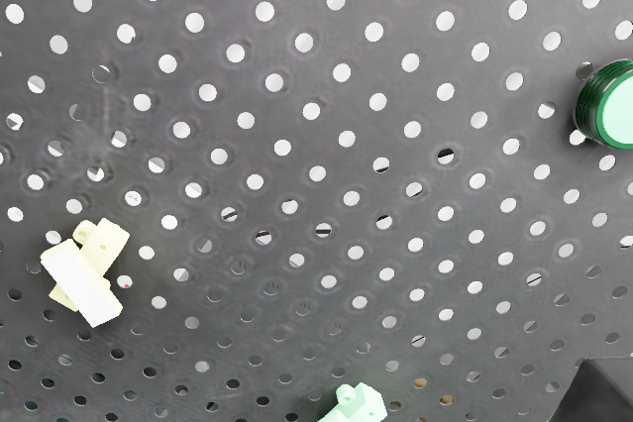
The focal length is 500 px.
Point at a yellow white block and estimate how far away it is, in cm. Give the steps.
Pixel: (97, 303)
Endpoints: (53, 246), (108, 319)
Size in pixels = √((108 − 53)² + (319 − 246)²) = 91 px
Physical size ≈ 3.3 cm
Distance from the camera = focal length × physical size ÷ size in pixels = 500 × 3.3 ÷ 91 = 18.1 cm
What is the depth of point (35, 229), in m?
0.188
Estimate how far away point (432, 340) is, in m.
0.206
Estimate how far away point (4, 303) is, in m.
0.200
